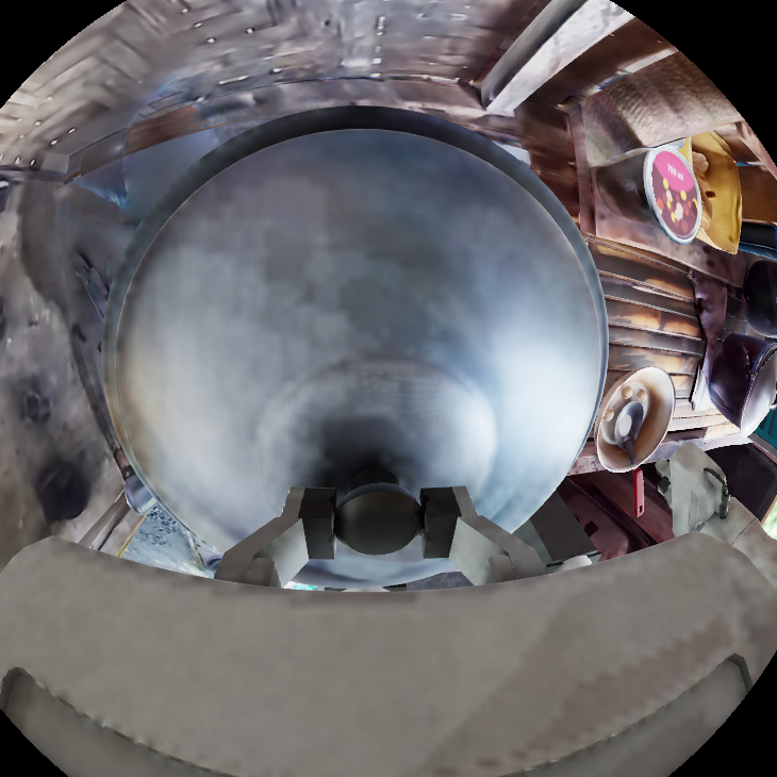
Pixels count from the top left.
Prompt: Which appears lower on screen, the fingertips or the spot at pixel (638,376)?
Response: The fingertips are lower in the picture.

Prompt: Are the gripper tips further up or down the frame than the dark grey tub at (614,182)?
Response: In the frame, the gripper tips appear further down.

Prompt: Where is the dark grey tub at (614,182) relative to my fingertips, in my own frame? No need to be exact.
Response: To get to the dark grey tub at (614,182): 0.29 m to the right, 0.23 m up and 0.25 m forward.

